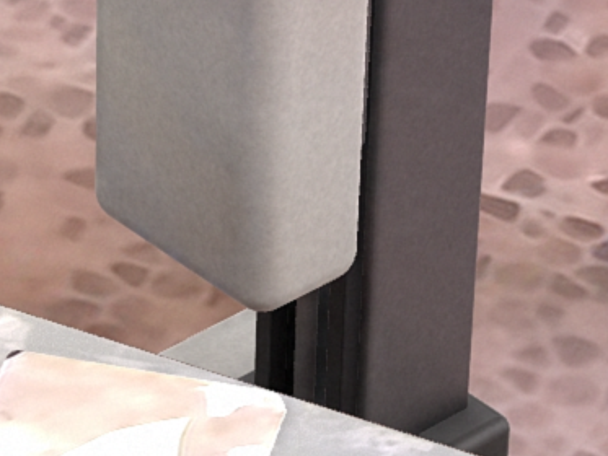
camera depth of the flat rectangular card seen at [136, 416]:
2.55 meters
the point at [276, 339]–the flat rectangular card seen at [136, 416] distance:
0.74 meters
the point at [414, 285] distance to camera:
3.24 meters
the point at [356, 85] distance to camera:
3.05 meters
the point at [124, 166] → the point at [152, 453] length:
0.62 meters
